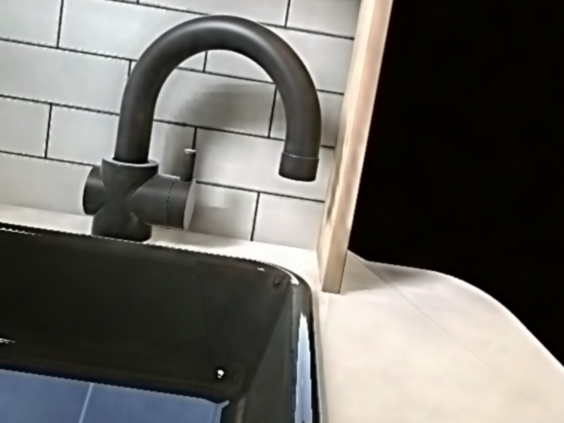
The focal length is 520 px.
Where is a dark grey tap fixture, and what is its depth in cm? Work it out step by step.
Position in the image: (183, 211)
Edges: (176, 228), (191, 150)
Size in pixels = sqrt((191 - 176)^2 + (228 - 150)^2) = 79 px
Real size: about 4.9 cm
Distance = focal length * real size / size in pixels = 520 * 4.9 / 79 = 32.3 cm
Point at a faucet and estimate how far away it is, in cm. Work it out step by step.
Position in the image: (116, 211)
Edges: (83, 191), (166, 204)
Size in pixels = sqrt((166 - 83)^2 + (204 - 191)^2) = 84 px
Real size: about 5.0 cm
Distance = focal length * real size / size in pixels = 520 * 5.0 / 84 = 31.0 cm
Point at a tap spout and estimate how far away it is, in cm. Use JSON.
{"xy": [183, 35], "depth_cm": 29.4}
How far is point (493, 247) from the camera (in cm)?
114.5
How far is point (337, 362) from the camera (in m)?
0.210
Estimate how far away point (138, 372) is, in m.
0.281
